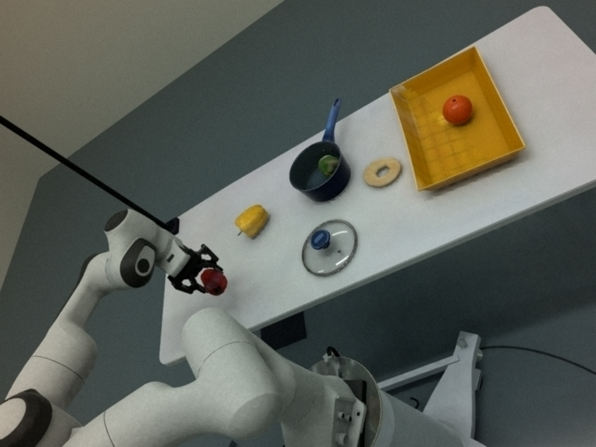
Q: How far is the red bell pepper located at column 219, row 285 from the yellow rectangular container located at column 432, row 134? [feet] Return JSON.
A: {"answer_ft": 2.3}
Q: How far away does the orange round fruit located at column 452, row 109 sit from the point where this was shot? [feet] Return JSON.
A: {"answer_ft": 3.8}
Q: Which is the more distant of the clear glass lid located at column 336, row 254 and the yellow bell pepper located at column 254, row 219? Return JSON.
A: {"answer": "yellow bell pepper"}
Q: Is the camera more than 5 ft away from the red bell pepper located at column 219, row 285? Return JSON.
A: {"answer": false}
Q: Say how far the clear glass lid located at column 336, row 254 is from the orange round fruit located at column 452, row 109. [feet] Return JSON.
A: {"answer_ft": 1.5}
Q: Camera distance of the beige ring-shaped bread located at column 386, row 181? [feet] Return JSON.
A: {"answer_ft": 4.0}
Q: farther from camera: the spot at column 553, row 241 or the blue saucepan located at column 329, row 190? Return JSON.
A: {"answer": "spot at column 553, row 241"}
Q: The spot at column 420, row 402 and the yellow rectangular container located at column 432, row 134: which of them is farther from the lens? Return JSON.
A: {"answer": "spot at column 420, row 402"}
